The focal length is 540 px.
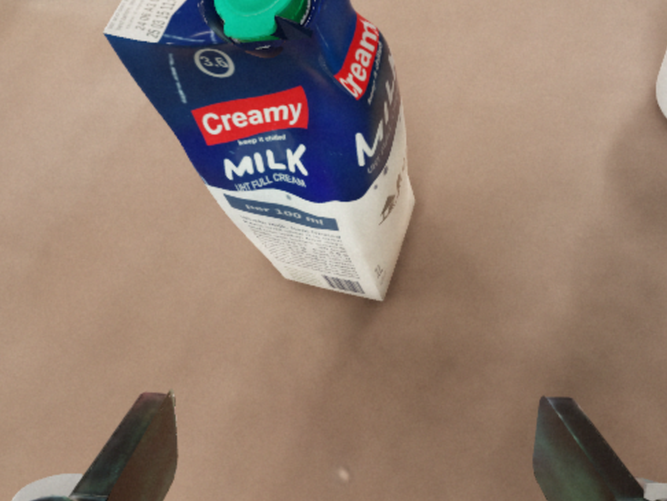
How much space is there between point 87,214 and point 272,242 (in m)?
0.221

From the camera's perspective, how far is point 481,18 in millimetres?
419

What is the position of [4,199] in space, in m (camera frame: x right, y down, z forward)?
(-0.289, -0.044, 0.480)

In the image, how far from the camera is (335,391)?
1.039 feet

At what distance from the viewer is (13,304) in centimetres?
42.1

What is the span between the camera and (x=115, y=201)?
0.441m

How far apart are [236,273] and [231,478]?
5.25 inches

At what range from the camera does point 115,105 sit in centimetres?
49.7

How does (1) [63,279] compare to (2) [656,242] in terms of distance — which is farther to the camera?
(1) [63,279]

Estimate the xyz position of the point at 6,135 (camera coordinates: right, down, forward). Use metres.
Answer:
(-0.313, -0.110, 0.522)

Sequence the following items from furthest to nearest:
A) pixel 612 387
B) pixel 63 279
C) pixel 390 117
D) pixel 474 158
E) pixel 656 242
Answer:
pixel 63 279, pixel 474 158, pixel 656 242, pixel 612 387, pixel 390 117

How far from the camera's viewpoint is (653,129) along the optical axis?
335mm

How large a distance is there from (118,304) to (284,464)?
17.6 centimetres

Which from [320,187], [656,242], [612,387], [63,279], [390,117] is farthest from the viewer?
[63,279]

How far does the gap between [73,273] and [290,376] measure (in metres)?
0.204

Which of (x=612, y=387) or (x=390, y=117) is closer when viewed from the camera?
(x=390, y=117)

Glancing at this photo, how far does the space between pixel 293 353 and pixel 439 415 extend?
0.098 m

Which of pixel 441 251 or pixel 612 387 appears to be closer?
pixel 612 387

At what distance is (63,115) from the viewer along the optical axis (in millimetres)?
511

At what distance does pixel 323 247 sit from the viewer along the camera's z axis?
0.948ft

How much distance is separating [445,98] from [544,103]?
69 millimetres

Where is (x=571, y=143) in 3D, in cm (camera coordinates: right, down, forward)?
(15.6, -7.0, 34.7)

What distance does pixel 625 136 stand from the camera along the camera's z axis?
0.339m
